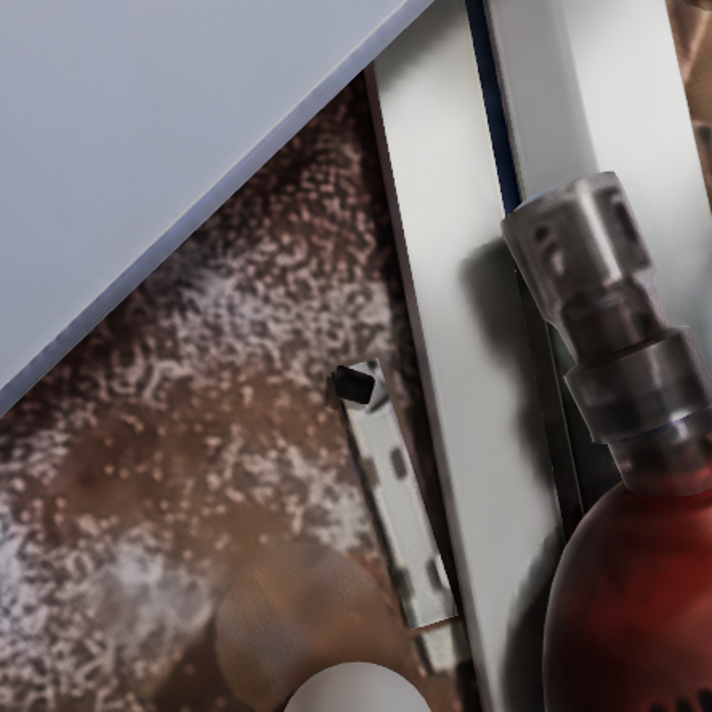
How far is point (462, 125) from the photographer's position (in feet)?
0.884

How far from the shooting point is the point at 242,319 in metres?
0.280

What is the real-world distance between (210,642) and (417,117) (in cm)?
18.0

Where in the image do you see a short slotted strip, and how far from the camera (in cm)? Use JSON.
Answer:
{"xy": [368, 438], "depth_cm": 27.4}

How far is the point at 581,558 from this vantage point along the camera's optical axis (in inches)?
9.20

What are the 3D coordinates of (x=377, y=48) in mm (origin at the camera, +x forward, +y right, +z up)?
(209, 6, 79)

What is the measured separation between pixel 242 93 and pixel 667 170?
145 millimetres

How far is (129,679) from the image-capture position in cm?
27.5

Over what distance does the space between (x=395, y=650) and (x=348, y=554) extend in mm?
33

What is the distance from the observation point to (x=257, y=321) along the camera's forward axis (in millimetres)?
280

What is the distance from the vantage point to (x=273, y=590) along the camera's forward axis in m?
0.276

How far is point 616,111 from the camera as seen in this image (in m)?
0.267

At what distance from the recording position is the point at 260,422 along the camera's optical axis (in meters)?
0.278

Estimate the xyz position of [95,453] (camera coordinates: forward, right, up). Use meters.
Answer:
(0.279, -0.085, -0.031)

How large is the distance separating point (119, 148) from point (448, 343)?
0.382 feet
